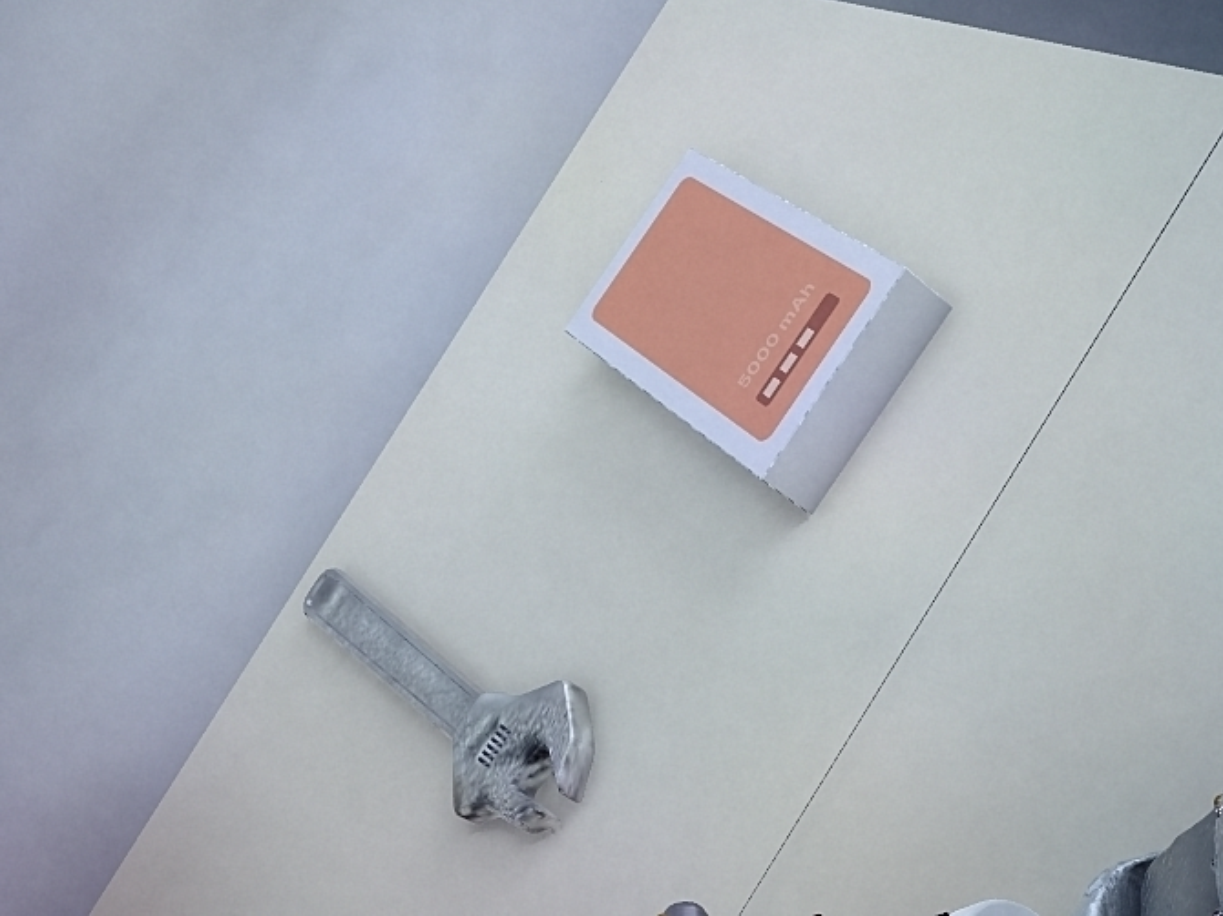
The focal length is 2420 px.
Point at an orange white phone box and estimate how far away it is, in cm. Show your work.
Pixel: (751, 367)
Edge pixels: (687, 423), (825, 222)
Apparent size = √((825 − 687)² + (423 − 222)²) = 244 px
Real size ≈ 10.0 cm
Distance = focal length × real size / apparent size = 2420 × 10.0 / 244 = 99.2 cm
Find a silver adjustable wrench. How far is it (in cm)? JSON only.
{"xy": [508, 765], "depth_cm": 98.8}
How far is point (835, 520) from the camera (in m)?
0.95
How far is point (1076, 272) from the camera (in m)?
0.93
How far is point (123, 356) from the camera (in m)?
1.13
